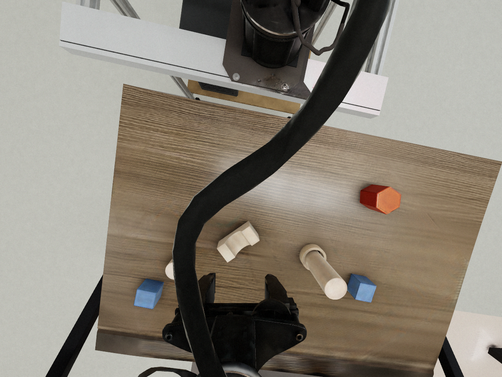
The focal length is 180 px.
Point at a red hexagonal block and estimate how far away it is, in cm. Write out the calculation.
Position in the image: (377, 199)
Endpoints: (378, 211), (381, 185)
Apparent size = √((381 − 378)² + (211 − 185)²) = 26 px
Actual size ≈ 4.2 cm
Distance from the camera = focal length × actual size ÷ apparent size = 180 × 4.2 ÷ 26 = 29.1 cm
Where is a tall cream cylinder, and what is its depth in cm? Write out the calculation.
Position in the image: (328, 283)
Endpoints: (305, 255), (343, 296)
Apparent size = √((343 − 305)² + (296 − 255)²) = 56 px
Actual size ≈ 7.8 cm
Distance from the camera = focal length × actual size ÷ apparent size = 180 × 7.8 ÷ 56 = 25.1 cm
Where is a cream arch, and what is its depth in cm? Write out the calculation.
Position in the image: (252, 238)
Endpoints: (220, 253), (255, 229)
Apparent size = √((255 − 220)² + (253 − 229)²) = 42 px
Actual size ≈ 6.4 cm
Distance from the camera = focal length × actual size ÷ apparent size = 180 × 6.4 ÷ 42 = 27.4 cm
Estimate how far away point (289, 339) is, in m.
0.13
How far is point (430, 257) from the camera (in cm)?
33.2
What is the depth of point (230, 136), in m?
0.29
